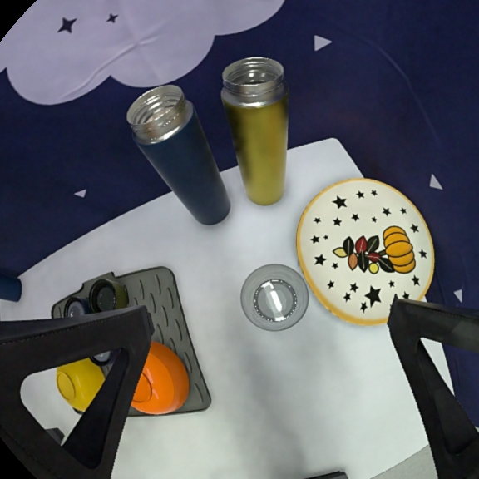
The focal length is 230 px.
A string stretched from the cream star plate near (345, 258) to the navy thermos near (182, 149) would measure 256 mm.
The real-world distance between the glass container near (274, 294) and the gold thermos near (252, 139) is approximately 199 mm.
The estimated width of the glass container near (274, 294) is 74 mm.
